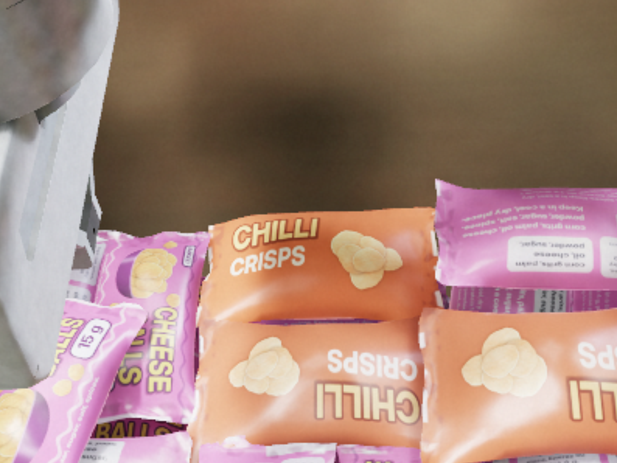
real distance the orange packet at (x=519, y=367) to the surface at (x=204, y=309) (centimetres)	19
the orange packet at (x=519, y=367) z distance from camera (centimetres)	47
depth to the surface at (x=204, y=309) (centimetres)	56
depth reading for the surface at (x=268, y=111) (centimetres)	53
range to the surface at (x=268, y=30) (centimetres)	48
